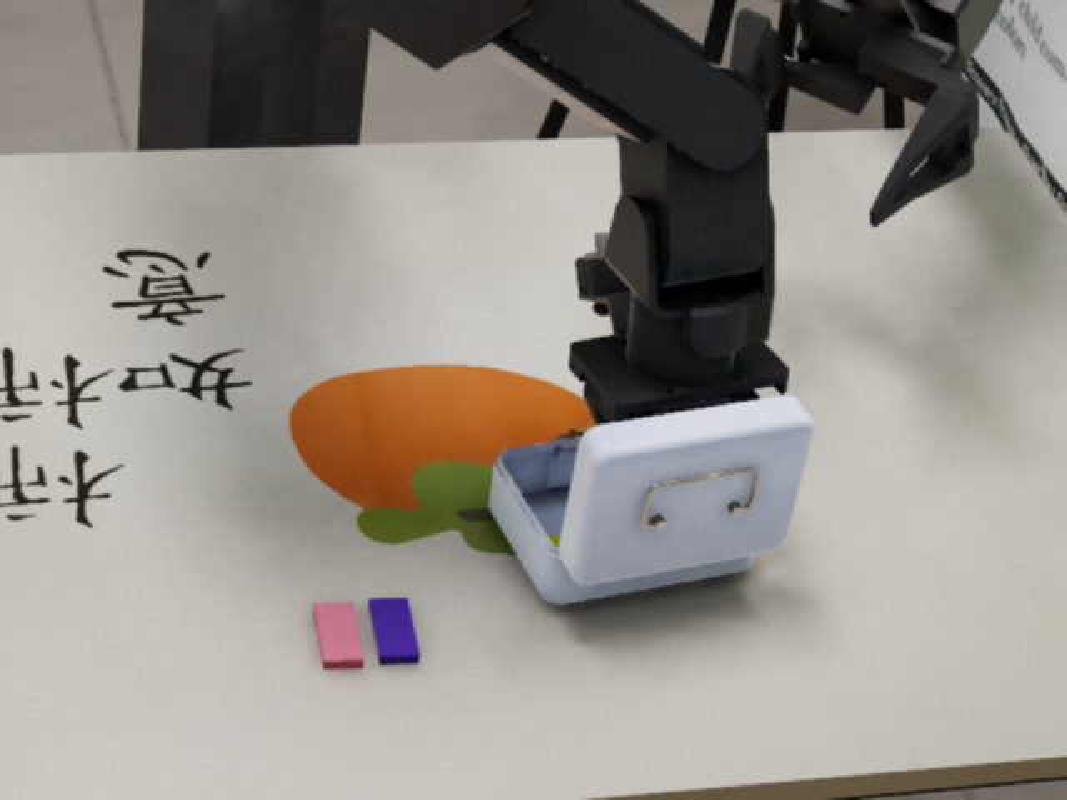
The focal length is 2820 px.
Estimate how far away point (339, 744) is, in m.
1.39
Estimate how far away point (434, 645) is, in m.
1.46
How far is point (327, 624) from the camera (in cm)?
145.3
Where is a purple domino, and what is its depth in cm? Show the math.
Location: (390, 625)
Edges: (373, 634), (413, 627)
Size in pixels = √((413 - 373)² + (634 - 627)²) = 41 px
Real size ≈ 2.2 cm
Distance = focal length × real size / size in pixels = 2820 × 2.2 / 41 = 151.3 cm
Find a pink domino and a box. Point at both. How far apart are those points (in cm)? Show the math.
Pink domino: at (335, 655), depth ≈ 143.5 cm
Box: at (619, 490), depth ≈ 141.6 cm
Difference in the image plane ≈ 16.7 cm
Depth difference = 143.5 - 141.6 = 1.9 cm
Total distance = √(difference in the image plane² + depth difference²) = √(16.7² + 1.9²) = 16.8 cm
